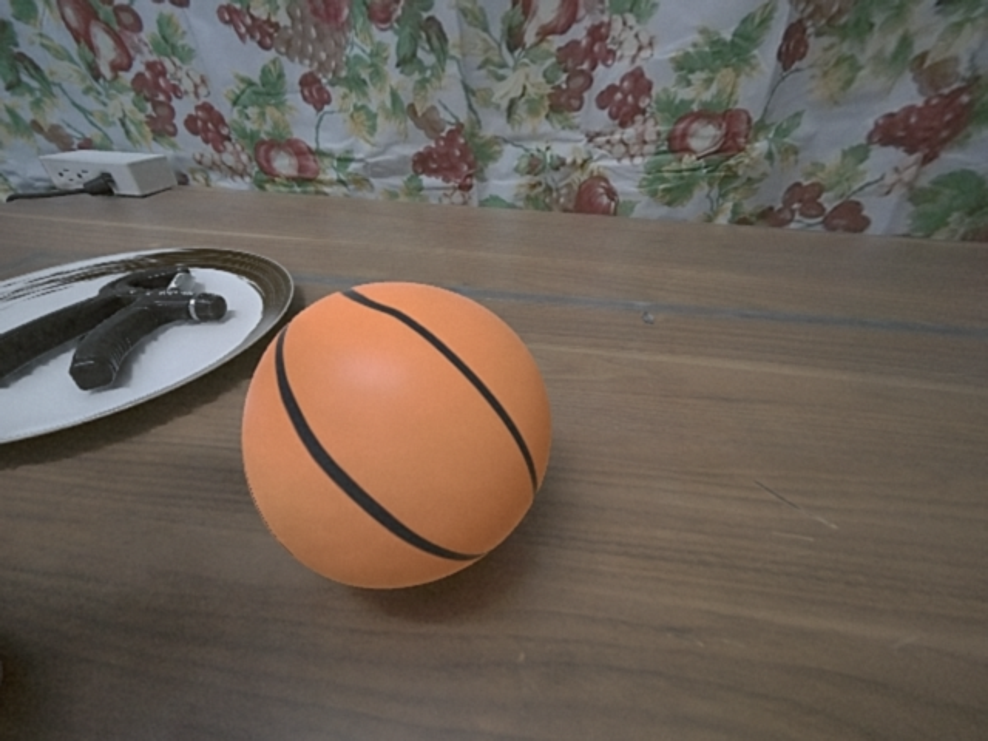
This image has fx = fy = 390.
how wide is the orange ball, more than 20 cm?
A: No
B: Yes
A
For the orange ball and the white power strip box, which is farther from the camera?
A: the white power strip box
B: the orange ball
A
